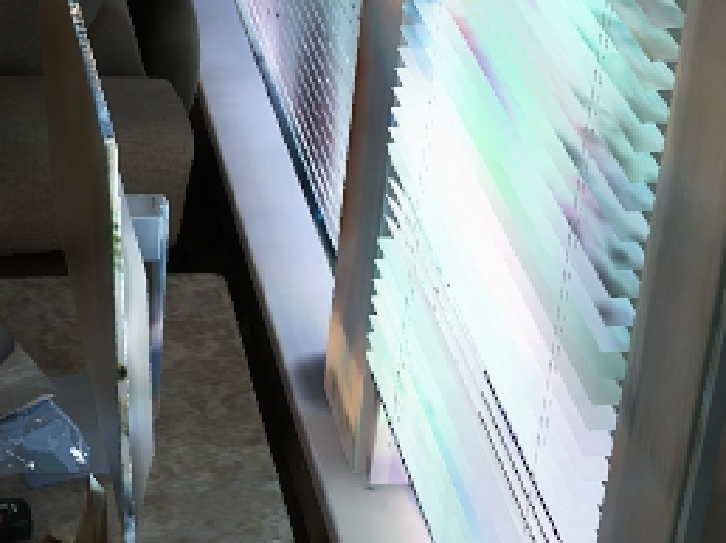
depth from camera for the spot at (133, 46)
(in m) Digits only.
Answer:
2.50
The clear plastic bag at pixel (9, 445) and the monitor at pixel (122, 358): which one is nearer to the camera?
Answer:
monitor
Checking: how far is the spot at (676, 279) from my camera right now? (in m) Digits only.
Answer:
1.31
